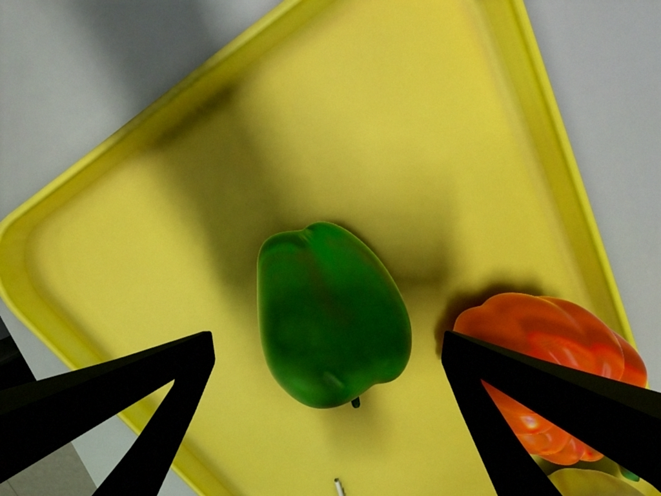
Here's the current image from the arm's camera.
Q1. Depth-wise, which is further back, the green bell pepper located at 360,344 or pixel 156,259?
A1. pixel 156,259

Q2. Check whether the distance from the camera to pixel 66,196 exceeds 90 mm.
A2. yes

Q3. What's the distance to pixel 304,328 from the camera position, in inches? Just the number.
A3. 3.7

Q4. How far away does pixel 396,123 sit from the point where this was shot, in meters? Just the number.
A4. 0.126

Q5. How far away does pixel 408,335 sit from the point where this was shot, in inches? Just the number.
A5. 4.2

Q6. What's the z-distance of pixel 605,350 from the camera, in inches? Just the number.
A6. 3.9

